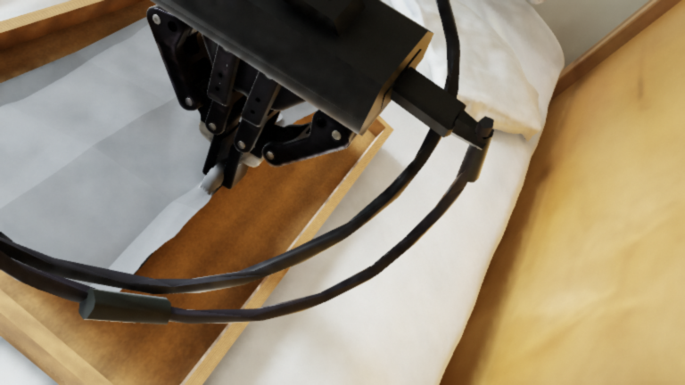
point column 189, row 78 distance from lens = 290 millimeters
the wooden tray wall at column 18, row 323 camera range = 253 millimeters
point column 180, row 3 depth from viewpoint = 152 millimeters
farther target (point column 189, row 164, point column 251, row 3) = point column 189, row 164
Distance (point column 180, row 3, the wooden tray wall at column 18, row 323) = 191 millimeters
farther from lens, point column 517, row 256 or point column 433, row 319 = point column 517, row 256
